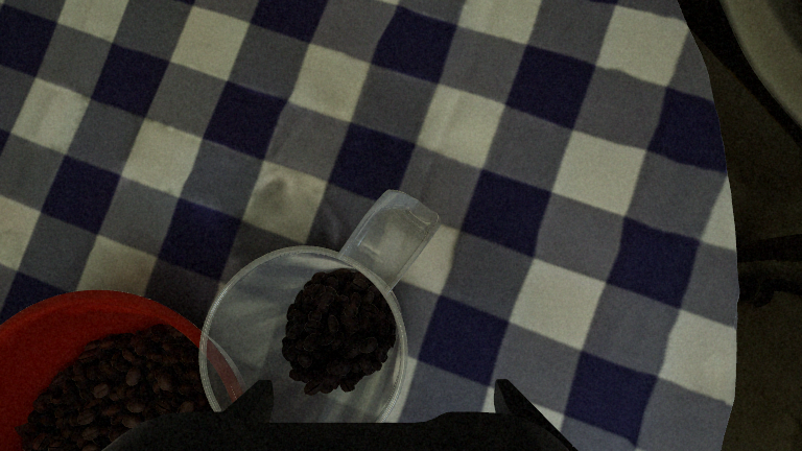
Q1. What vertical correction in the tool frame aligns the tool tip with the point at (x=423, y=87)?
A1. up by 9.4 centimeters

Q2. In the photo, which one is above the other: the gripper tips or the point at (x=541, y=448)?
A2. the gripper tips

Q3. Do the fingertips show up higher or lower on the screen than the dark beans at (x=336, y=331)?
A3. lower

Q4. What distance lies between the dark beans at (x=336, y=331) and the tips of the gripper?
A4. 7.5 centimeters

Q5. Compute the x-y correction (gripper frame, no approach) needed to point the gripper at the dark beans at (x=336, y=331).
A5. left by 2.8 centimeters, down by 2.3 centimeters

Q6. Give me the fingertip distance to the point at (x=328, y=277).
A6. 10.1 centimeters

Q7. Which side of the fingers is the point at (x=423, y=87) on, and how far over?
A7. right by 2.0 centimeters

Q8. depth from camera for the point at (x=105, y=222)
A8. 26.2 centimeters

